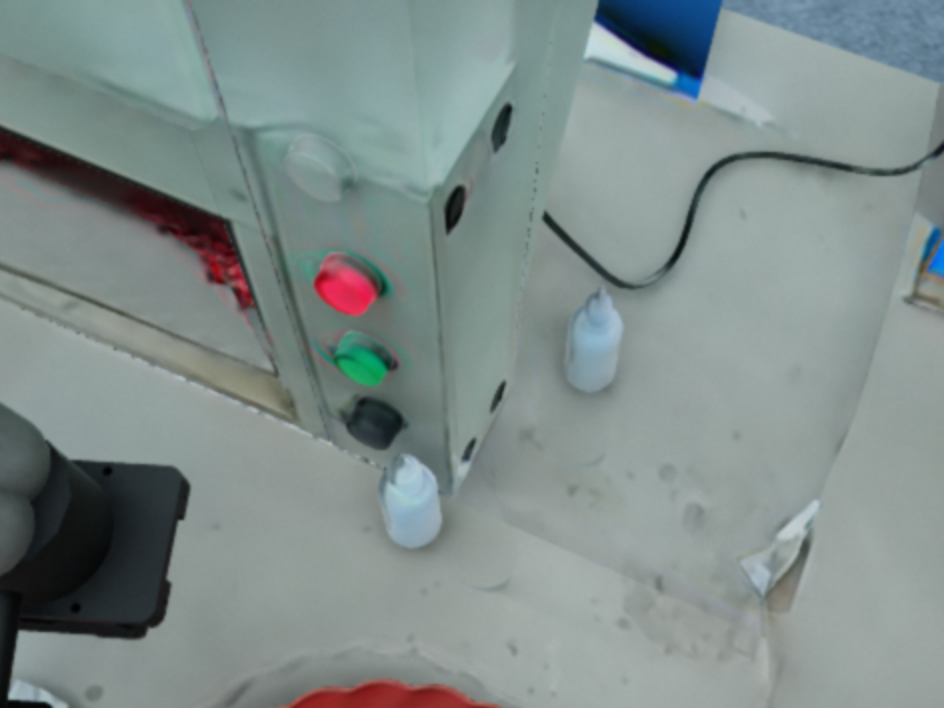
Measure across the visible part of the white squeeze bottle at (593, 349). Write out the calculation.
Actual size ~ 3.2 cm
Endpoints: (566, 344), (617, 354)
Size in pixels = sqrt((617 - 566)**2 + (354 - 344)**2) = 52 px
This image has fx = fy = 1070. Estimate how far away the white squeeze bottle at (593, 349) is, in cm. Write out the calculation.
Depth = focal length * actual size / size in pixels = 1070 * 3.2 / 52 = 65.8 cm
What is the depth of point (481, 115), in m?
0.42
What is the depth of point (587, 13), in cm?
50.8
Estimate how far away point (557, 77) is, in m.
0.50
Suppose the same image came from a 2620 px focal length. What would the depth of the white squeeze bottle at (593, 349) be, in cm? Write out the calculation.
Depth = focal length * actual size / size in pixels = 2620 * 3.2 / 52 = 161.2 cm
